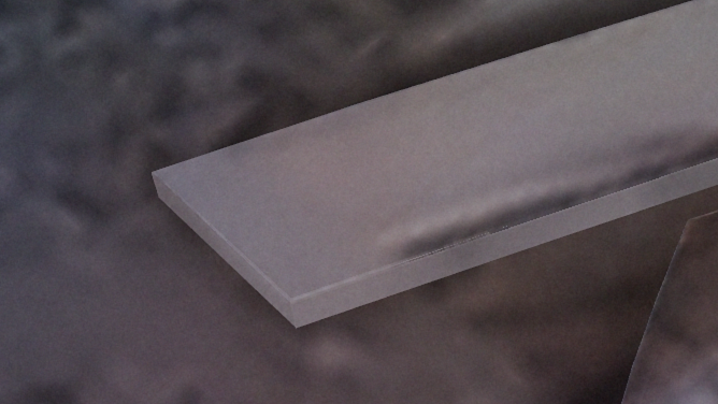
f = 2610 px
Question: Along the viewing direction, how far away is the surface at (689, 182)?
Answer: 33.9 in.

Question: Along the viewing direction, how far away is the surface at (174, 208)?
Answer: 34.6 in.

Question: Along the viewing direction, how far away is the surface at (483, 102)?
Answer: 34.5 in.

